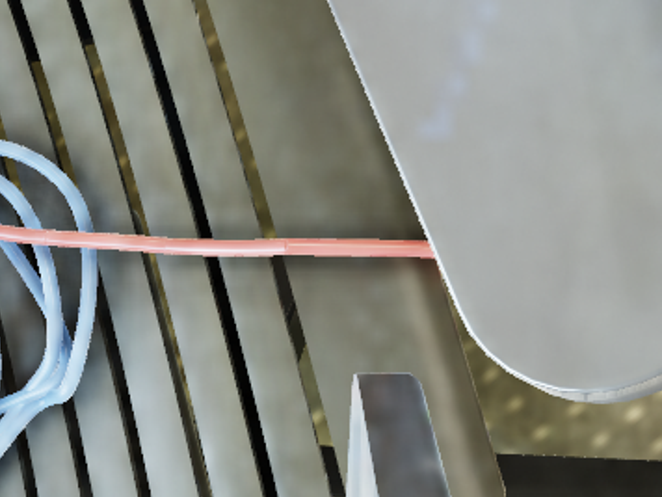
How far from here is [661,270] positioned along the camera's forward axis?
0.221 metres

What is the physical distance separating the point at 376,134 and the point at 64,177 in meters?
0.120

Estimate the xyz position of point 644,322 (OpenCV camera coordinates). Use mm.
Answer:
(45, 11, 220)

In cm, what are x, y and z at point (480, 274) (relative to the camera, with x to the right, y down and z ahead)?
(2.3, 0.4, 22.9)

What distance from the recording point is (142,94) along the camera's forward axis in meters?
0.562

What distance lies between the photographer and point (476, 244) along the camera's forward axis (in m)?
0.231

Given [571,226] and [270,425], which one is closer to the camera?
[571,226]

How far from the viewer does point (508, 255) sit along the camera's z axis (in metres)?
0.229

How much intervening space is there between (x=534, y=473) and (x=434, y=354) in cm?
38.6

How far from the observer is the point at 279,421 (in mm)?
517

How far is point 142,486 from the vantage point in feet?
1.951

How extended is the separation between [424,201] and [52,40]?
1.229 feet

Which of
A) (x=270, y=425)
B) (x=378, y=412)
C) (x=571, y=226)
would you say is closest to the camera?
(x=378, y=412)

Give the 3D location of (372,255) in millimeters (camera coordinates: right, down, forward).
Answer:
(14, 3, 515)

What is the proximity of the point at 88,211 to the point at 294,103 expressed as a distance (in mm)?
93

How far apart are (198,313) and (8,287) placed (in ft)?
0.302

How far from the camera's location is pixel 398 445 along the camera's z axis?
0.439ft

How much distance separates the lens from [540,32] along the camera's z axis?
0.768ft

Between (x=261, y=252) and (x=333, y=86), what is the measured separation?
68 millimetres

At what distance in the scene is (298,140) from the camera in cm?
53.7

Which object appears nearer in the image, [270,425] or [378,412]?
[378,412]

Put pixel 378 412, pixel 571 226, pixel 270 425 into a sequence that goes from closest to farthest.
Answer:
pixel 378 412 → pixel 571 226 → pixel 270 425
